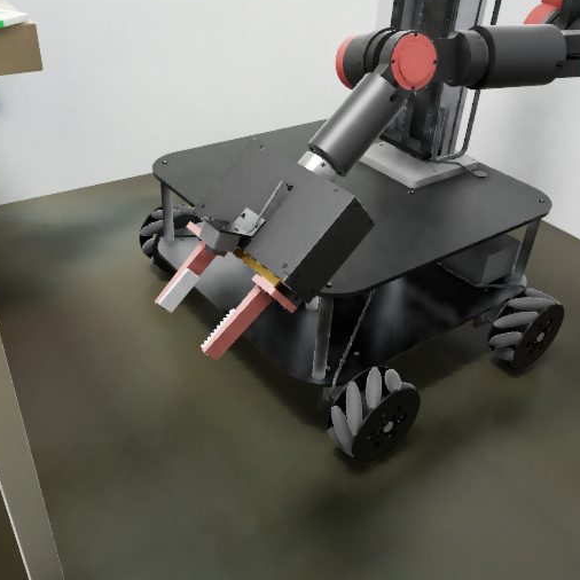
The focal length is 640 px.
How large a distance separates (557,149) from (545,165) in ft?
0.189

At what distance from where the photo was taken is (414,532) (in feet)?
3.079

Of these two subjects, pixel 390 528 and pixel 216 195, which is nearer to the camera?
pixel 216 195

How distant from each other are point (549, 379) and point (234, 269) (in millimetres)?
645

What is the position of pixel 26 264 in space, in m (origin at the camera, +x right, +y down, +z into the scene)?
(-0.594, -0.058, 1.456)

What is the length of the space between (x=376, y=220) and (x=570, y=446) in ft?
1.679

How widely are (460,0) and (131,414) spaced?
2.875 feet

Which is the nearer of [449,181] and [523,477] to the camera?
[523,477]

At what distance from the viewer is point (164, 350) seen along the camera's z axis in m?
1.241

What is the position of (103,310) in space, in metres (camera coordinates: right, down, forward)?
(-0.386, 0.042, 1.333)

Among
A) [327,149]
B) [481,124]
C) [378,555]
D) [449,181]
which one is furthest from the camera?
[481,124]

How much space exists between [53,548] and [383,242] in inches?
24.76

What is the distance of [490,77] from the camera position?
617 mm

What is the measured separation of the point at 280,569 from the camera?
879 millimetres

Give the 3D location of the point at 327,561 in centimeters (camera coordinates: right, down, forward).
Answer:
(5.2, 37.9, 89.3)

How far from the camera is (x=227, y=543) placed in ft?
2.975

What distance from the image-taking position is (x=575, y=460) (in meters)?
1.069

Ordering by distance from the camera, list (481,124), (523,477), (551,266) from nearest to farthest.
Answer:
1. (523,477)
2. (551,266)
3. (481,124)

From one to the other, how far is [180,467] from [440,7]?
0.884m

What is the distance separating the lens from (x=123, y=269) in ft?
4.786

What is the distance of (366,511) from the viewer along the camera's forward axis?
96.3cm

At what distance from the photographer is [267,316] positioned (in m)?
1.125

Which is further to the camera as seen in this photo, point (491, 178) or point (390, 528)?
point (491, 178)
